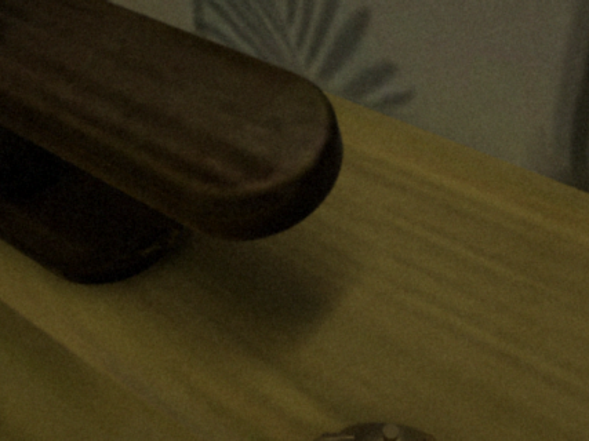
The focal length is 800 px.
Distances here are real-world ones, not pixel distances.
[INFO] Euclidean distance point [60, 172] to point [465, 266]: 15.1 centimetres
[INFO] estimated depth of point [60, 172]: 29.8 centimetres
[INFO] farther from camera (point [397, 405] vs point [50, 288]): point [50, 288]
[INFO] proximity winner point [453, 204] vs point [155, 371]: point [155, 371]
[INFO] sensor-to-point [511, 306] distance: 25.4 centimetres
